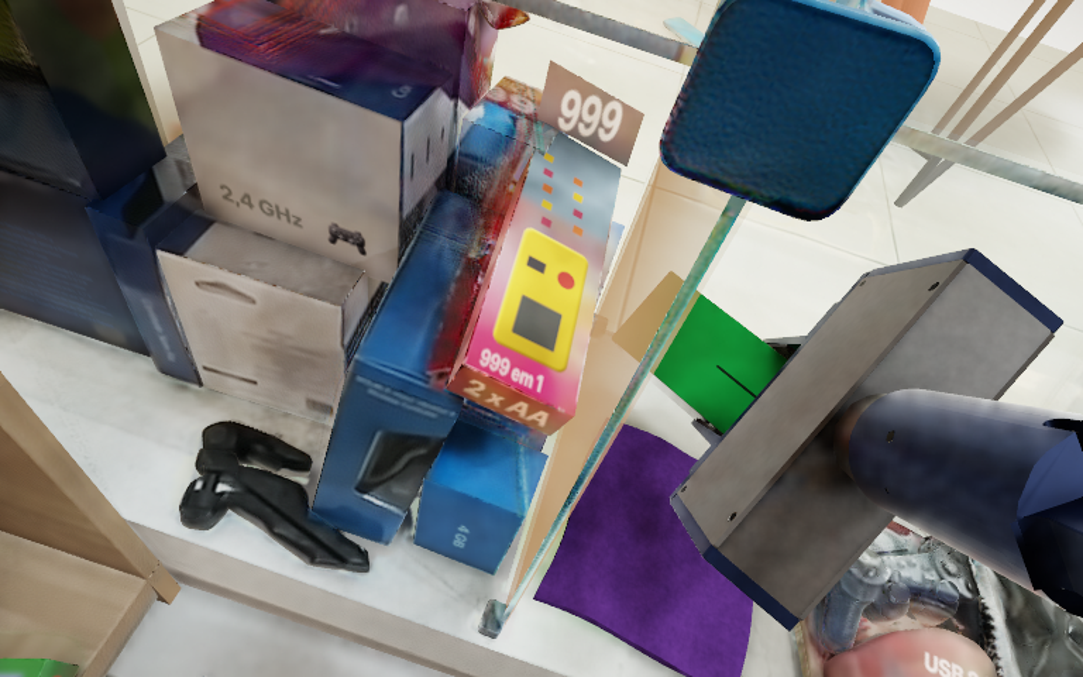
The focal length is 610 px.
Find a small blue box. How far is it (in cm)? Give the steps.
Location: (495, 473)
Edges: (423, 476), (525, 517)
Apparent size = √((525 − 423)² + (517 − 476)²) = 110 px
True size ≈ 6.6 cm
Distance = focal length × true size / apparent size = 610 × 6.6 / 110 = 36.6 cm
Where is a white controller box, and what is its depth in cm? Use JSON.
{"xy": [296, 90], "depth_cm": 32.0}
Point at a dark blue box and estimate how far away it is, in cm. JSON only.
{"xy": [138, 279], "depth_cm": 40.4}
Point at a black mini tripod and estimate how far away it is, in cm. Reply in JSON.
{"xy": [285, 505], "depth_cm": 42.2}
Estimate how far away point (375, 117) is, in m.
0.319
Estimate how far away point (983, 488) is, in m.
0.140
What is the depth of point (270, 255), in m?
0.394
